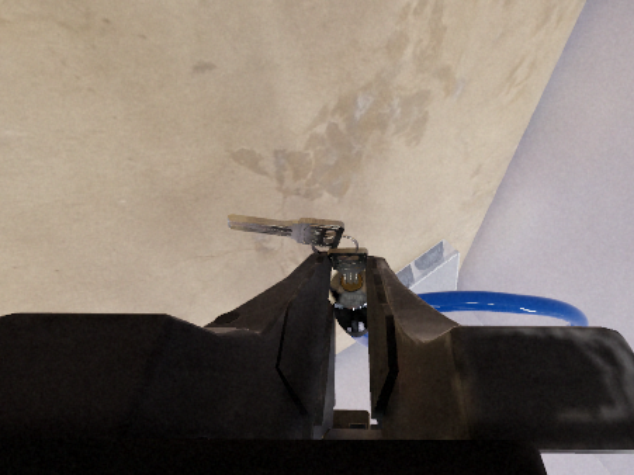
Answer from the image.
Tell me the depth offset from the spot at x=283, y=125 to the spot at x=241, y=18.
-5.4 cm.
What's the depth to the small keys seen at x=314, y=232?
12.8 cm.
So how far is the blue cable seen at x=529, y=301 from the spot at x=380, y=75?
17.7 cm.
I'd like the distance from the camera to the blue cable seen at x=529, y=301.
17.9 cm.
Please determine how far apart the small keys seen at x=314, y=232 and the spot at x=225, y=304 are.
24.0 cm.
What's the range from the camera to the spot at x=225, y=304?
34.2 cm.
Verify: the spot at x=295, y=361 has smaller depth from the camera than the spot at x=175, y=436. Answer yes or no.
No.
